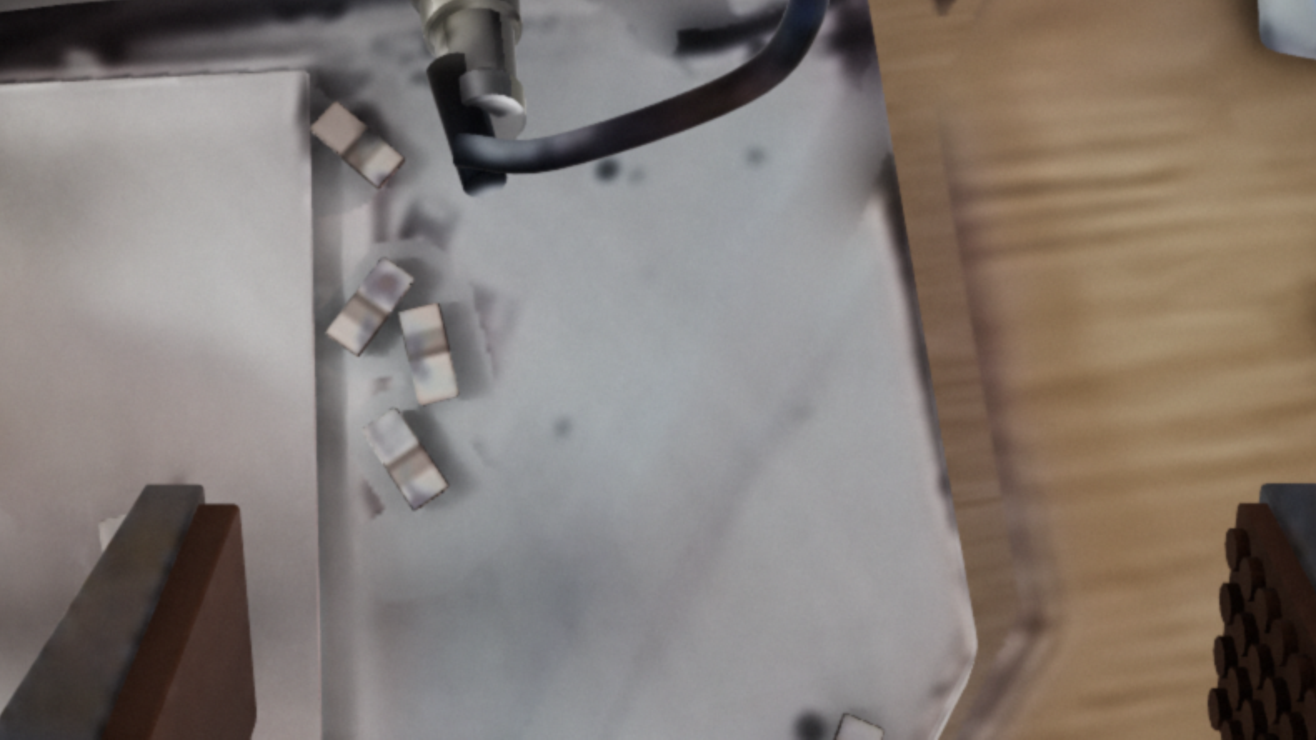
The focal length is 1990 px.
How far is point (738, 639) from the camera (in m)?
0.31
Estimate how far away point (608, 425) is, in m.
0.32
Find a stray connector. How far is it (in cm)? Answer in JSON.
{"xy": [412, 469], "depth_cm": 31.1}
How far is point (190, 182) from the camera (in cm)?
32.2
